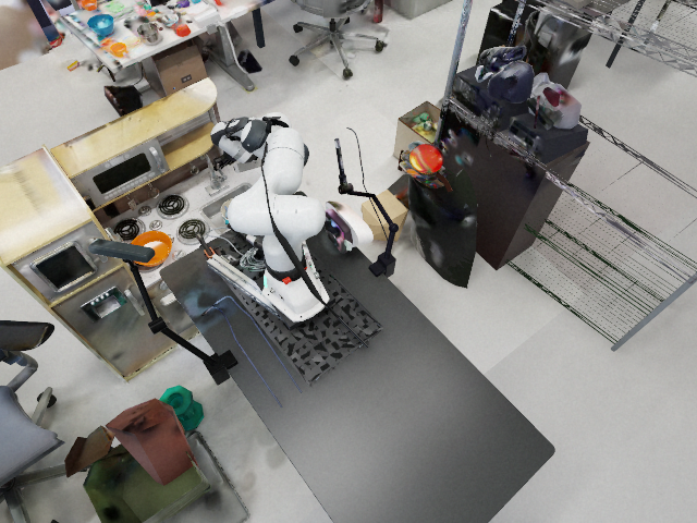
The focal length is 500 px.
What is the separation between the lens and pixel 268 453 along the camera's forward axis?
2.096 m

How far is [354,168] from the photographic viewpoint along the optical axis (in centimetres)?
299.6

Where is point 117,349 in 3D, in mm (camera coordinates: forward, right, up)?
(2026, -946, -358)

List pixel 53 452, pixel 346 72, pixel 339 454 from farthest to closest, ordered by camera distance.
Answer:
1. pixel 346 72
2. pixel 53 452
3. pixel 339 454

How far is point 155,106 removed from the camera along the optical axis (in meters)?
1.805

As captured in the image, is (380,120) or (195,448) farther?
(380,120)

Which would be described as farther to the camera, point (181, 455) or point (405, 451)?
point (181, 455)

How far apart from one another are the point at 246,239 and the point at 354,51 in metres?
2.434

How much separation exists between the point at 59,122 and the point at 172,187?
1.603 m

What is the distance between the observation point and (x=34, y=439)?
5.334ft

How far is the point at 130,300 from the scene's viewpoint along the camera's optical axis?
6.002ft

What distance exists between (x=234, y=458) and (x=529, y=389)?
4.397 ft

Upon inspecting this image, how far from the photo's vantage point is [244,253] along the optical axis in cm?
172.0

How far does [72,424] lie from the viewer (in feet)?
7.049

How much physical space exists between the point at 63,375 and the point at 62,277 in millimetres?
919

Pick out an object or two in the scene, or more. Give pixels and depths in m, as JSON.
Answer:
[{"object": "black bag", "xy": [452, 202], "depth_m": 2.156}, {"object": "microwave door", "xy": [126, 173], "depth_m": 1.769}, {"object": "toy kitchen appliance door", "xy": [61, 256], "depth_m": 1.524}]

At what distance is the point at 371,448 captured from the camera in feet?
4.543

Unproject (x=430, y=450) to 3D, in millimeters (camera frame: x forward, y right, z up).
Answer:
(1385, 230, -527)
